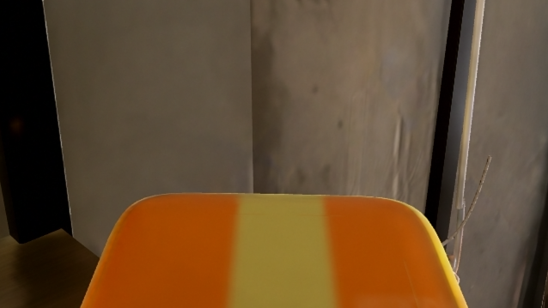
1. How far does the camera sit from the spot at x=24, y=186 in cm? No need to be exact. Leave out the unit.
34
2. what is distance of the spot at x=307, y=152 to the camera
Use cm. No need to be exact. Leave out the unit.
54
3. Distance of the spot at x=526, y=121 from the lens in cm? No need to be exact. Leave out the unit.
82
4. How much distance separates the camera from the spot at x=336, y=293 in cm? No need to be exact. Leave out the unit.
15
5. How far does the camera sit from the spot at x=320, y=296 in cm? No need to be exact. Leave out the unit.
14
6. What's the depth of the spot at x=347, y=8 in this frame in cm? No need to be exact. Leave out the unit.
51
